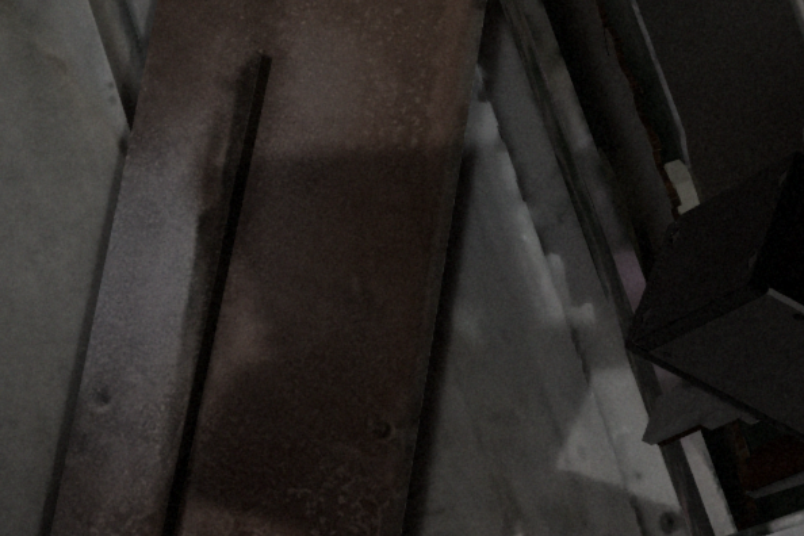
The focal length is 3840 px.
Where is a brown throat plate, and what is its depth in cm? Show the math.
Position in the image: (321, 202)
Edges: (100, 288), (431, 341)
Apparent size = √((431 − 100)² + (341 − 288)²) = 335 px
True size ≈ 12.0 cm
Depth = focal length × true size / apparent size = 3840 × 12.0 / 335 = 137.6 cm
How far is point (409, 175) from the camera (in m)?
1.380
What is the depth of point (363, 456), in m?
1.345
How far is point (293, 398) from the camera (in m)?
1.352
